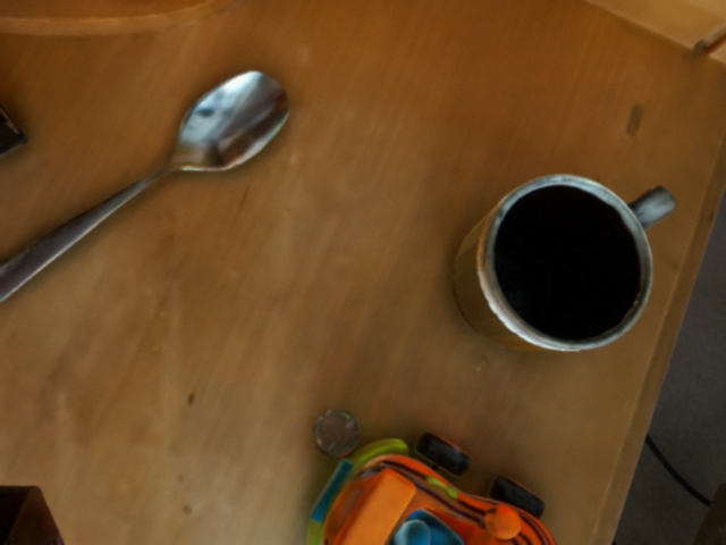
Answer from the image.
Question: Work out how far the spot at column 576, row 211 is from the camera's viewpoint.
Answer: 31.6 centimeters

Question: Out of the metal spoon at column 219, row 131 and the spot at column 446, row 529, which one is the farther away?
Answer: the metal spoon at column 219, row 131

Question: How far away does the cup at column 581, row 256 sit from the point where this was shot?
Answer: 34.1 centimeters

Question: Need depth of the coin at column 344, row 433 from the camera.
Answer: 34.4 centimeters

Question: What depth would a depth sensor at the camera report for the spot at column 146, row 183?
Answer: 34.1 centimeters

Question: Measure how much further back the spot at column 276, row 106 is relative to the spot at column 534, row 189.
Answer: 6.5 centimeters

